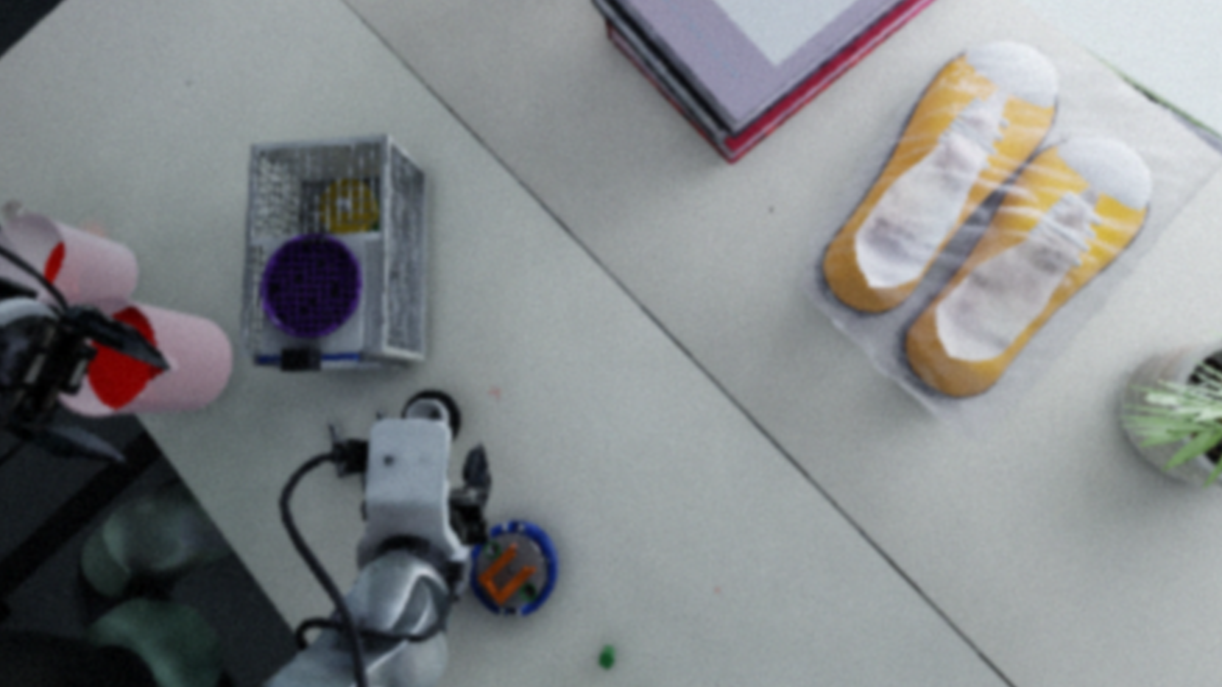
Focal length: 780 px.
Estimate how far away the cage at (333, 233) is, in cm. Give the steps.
Physical size ≈ 18.1 cm
Endpoints: (333, 136), (333, 368)
Apparent size = 368 - 136 = 232 px
Distance from the camera = focal length × physical size / apparent size = 780 × 18.1 / 232 = 60.9 cm
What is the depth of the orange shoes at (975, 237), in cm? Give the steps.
Physical size ≈ 26.3 cm
Endpoints: (871, 362), (1109, 78)
Apparent size = √((1109 - 871)² + (362 - 78)²) = 371 px
Distance from the camera = focal length × physical size / apparent size = 780 × 26.3 / 371 = 55.3 cm
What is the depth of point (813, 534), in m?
0.605
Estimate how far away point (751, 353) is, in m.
0.637
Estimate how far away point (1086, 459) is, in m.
0.585
